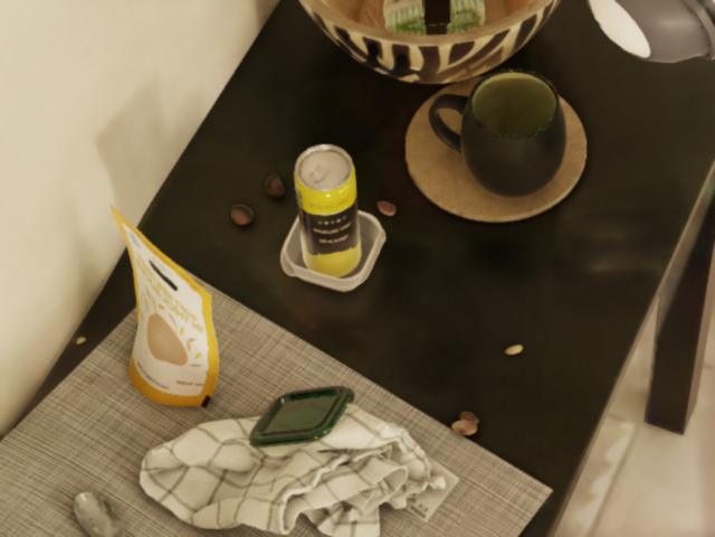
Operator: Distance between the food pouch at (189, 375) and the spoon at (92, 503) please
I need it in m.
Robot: ~0.15 m
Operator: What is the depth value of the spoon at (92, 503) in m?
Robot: ~2.04 m
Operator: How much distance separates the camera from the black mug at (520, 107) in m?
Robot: ~2.23 m
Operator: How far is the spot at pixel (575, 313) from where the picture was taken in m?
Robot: ~2.15 m
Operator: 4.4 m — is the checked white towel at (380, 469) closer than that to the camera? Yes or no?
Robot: yes
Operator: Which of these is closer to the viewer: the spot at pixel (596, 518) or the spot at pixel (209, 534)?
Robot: the spot at pixel (209, 534)
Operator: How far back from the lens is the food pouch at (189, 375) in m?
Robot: ~2.07 m
